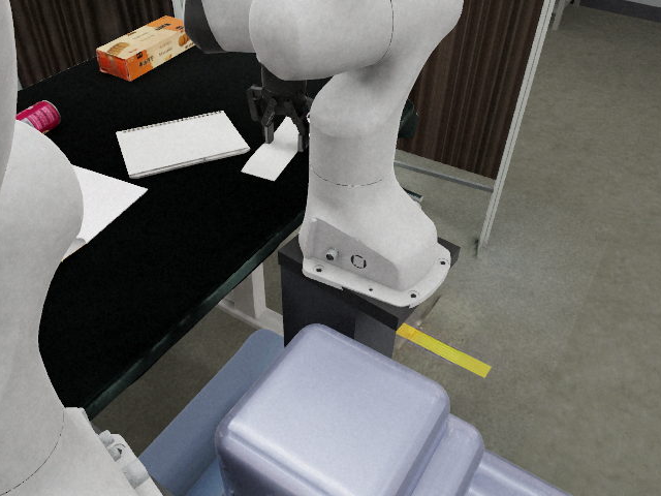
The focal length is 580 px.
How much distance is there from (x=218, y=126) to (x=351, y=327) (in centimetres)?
49.2

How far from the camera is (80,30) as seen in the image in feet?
4.986

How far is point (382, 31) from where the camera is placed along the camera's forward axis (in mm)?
592

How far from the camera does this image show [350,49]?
581 millimetres

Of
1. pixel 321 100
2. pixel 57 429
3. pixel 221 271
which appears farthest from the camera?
pixel 221 271

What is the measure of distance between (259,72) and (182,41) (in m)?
0.212

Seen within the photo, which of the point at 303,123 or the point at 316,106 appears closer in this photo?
the point at 316,106

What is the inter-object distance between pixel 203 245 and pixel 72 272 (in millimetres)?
186

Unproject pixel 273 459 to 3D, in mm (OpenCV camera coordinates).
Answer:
(-59, 216, 594)

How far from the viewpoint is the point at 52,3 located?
1.472 meters

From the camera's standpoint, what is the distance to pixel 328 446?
603mm

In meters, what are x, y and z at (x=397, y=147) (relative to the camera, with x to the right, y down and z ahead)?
(0.213, -0.323, 1.862)

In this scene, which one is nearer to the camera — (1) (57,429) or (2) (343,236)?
(1) (57,429)

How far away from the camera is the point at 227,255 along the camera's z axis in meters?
0.853

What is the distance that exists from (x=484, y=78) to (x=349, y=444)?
1278 mm

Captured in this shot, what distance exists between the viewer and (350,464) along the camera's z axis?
0.590m

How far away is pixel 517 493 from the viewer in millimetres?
950
